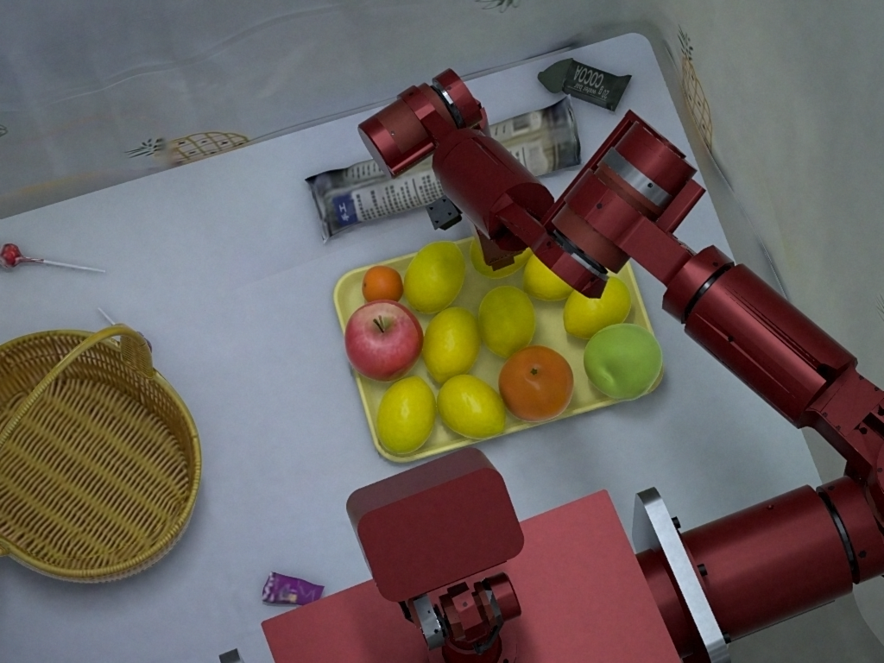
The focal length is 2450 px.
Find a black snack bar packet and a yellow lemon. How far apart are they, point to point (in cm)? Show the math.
Black snack bar packet: at (609, 96), depth ≈ 262.2 cm
Yellow lemon: at (467, 394), depth ≈ 246.1 cm
Offset across the image ≈ 35.1 cm
Depth offset = 262.2 − 246.1 = 16.1 cm
Straight-line distance = √(offset across the image² + depth offset²) = √(35.1² + 16.1²) = 38.6 cm
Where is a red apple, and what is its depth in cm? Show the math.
Location: (389, 344)
Edge pixels: (384, 299), (384, 382)
Size in pixels = 382 − 299 = 83 px
True size ≈ 8.5 cm
Distance = focal length × true size / size in pixels = 2450 × 8.5 / 83 = 250.9 cm
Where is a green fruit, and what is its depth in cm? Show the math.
Location: (617, 356)
Edge pixels: (596, 387), (650, 332)
Size in pixels = √((650 − 596)² + (387 − 332)²) = 77 px
True size ≈ 7.9 cm
Distance = focal length × true size / size in pixels = 2450 × 7.9 / 77 = 251.4 cm
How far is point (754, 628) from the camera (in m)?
1.93
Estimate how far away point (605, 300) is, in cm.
249.2
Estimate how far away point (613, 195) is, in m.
1.97
